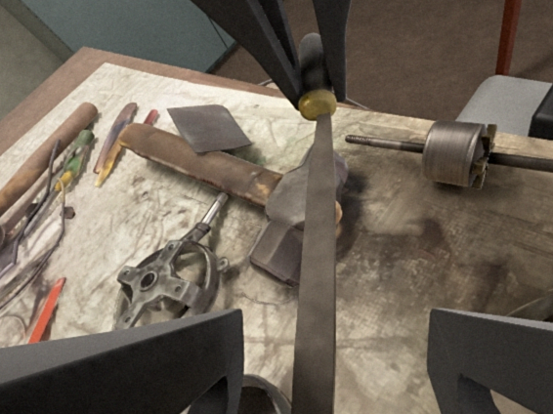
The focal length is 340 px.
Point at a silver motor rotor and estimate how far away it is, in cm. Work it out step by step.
Location: (452, 140)
Edge pixels: (459, 185), (465, 122)
Span in pixels = sqrt((465 - 459)^2 + (185 - 122)^2) = 63 px
Actual span: about 4.1 cm
Distance = focal length * actual span / span in pixels = 340 * 4.1 / 63 = 22.1 cm
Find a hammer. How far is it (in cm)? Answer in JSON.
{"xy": [283, 208], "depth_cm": 24.3}
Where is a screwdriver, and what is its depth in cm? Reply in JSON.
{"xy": [77, 162], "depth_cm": 43.8}
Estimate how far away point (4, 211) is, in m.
0.413
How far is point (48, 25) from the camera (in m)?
1.080
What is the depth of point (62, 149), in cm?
46.3
